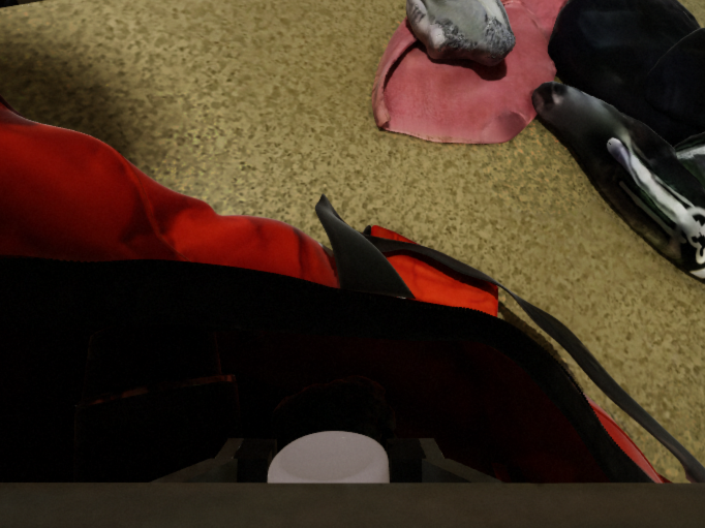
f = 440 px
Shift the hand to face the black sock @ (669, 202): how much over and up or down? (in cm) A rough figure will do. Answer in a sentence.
In the plane normal to the approach direction, the tool must move to align with the black sock @ (669, 202) by 28 centimetres right and 12 centimetres up.
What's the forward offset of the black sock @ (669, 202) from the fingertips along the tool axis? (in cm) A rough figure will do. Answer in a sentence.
The approach-axis offset between the TCP and the black sock @ (669, 202) is 23 centimetres.
